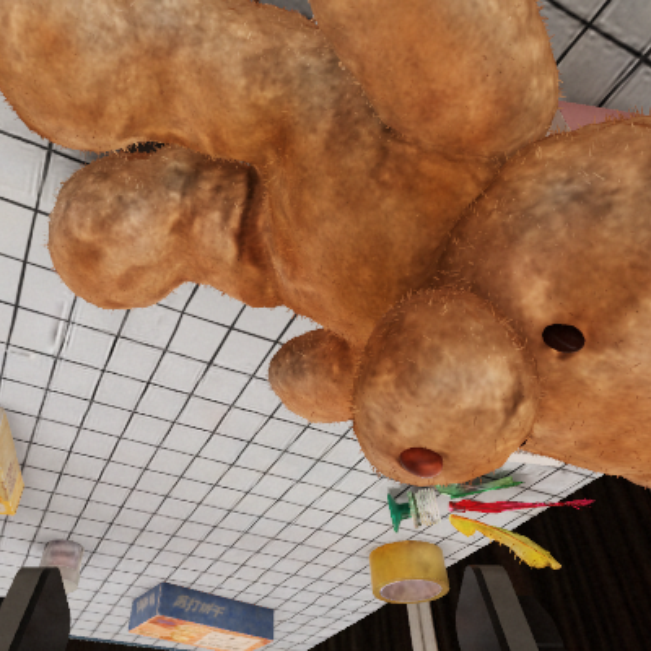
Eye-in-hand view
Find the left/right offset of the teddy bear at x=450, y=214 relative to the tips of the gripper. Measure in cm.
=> right: 6.5
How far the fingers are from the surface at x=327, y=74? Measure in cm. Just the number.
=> 18.8
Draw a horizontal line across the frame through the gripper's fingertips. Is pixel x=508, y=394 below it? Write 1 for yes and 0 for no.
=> 0
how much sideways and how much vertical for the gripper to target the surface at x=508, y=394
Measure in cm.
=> right: 7.3; up: 0.8
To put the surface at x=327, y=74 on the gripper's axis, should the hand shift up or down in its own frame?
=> up
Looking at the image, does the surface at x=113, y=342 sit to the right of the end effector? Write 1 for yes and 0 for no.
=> 0
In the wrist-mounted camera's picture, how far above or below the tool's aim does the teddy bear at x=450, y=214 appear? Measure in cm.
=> up: 4.7
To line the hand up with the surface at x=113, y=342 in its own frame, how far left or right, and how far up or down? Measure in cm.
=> left: 12.9; down: 11.9
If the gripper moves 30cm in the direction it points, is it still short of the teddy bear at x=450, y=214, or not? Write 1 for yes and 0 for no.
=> 0
